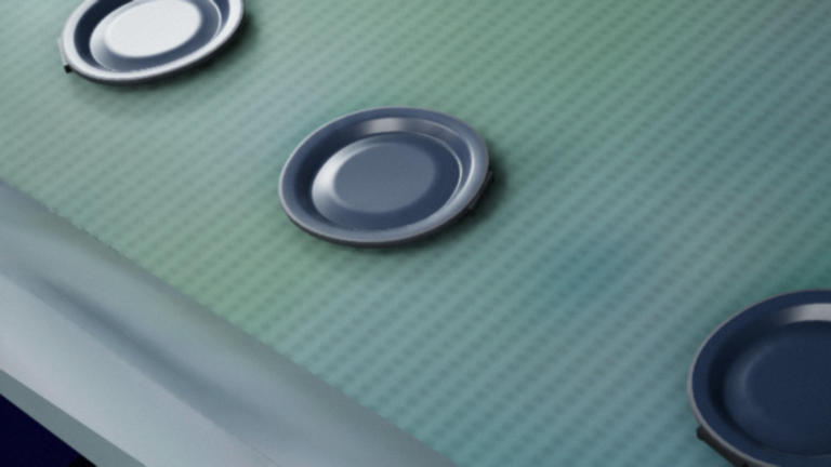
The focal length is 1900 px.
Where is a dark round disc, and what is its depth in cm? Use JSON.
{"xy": [398, 183], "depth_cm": 60.5}
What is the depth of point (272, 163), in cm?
62.8
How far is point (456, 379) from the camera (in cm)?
54.2
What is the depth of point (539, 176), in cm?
60.2
